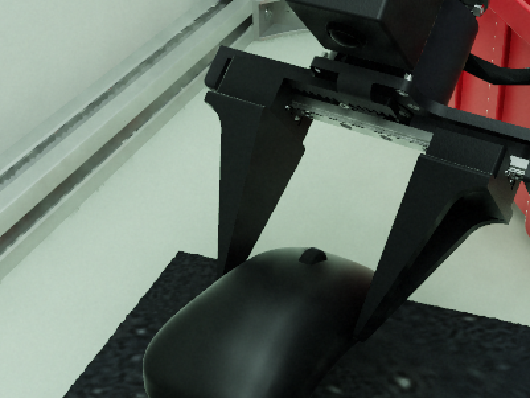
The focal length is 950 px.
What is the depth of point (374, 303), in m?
0.374
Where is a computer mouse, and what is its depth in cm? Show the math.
Location: (290, 295)
Endpoints: (207, 288), (319, 383)
Span in pixels = √((319 - 207)² + (383 - 288)²) = 147 px
Real span ≈ 5.8 cm
Distance = focal length · real span / span in pixels = 950 · 5.8 / 147 = 37.5 cm
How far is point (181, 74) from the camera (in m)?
0.701
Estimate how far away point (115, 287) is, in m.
0.525
